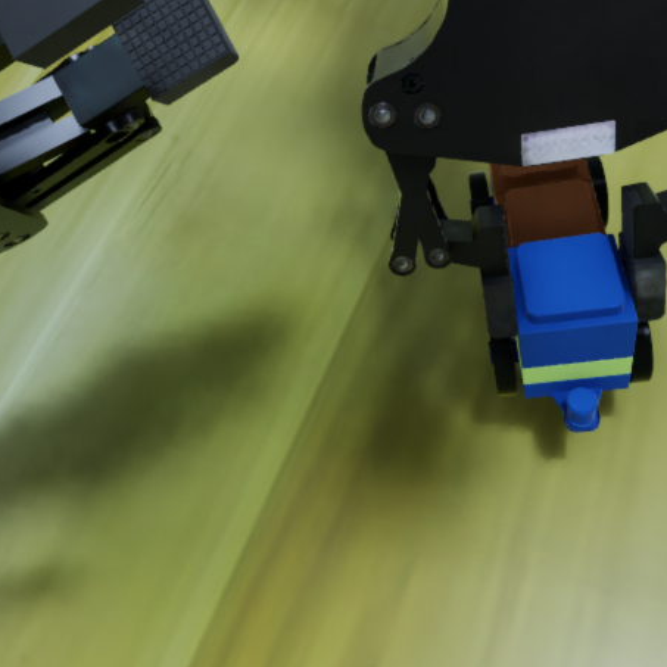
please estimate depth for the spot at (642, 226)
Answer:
7.3 inches.
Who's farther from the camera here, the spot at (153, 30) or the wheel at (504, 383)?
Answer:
The wheel at (504, 383).
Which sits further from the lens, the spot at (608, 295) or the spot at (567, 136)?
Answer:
The spot at (608, 295).
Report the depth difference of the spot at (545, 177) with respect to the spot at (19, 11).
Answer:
5.5 inches.
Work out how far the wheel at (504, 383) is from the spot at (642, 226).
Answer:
2.5 inches.
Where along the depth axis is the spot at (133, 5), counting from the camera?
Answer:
3.9 inches.
